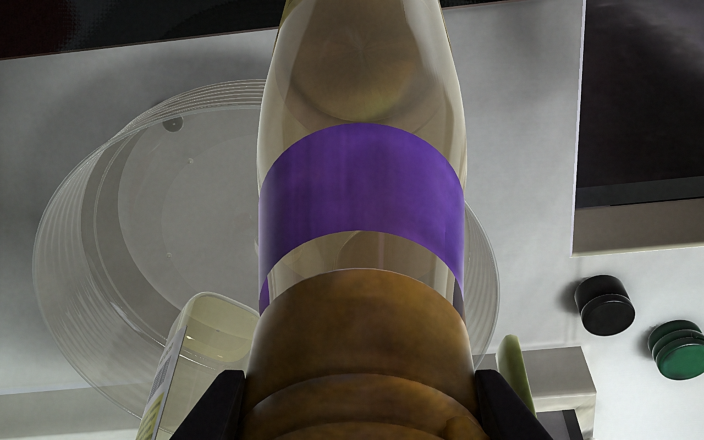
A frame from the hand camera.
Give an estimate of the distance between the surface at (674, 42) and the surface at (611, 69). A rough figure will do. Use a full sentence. The direct distance between the surface at (674, 42) and the surface at (611, 69) works out to 8 centimeters.
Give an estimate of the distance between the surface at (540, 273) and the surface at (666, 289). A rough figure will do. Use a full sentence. The direct distance between the surface at (540, 273) and the surface at (666, 289) works out to 8 centimeters.
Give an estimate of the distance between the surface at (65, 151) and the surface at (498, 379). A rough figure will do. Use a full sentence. The direct distance between the surface at (65, 151) and the surface at (498, 379) works out to 35 centimeters.
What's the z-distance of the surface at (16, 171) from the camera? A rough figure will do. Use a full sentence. The scene depth at the surface at (16, 171) is 40 centimeters.
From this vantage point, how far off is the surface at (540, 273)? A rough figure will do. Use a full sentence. The camera sees the surface at (540, 273) at a depth of 44 centimeters.
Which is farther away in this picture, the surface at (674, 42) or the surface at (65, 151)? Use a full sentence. When the surface at (674, 42) and the surface at (65, 151) are compared by camera distance, the farther is the surface at (674, 42).
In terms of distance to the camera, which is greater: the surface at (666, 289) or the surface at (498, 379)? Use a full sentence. For the surface at (666, 289) versus the surface at (498, 379), the deeper object is the surface at (666, 289).
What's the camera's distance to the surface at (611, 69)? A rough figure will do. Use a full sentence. The distance between the lens and the surface at (611, 69) is 66 centimeters.
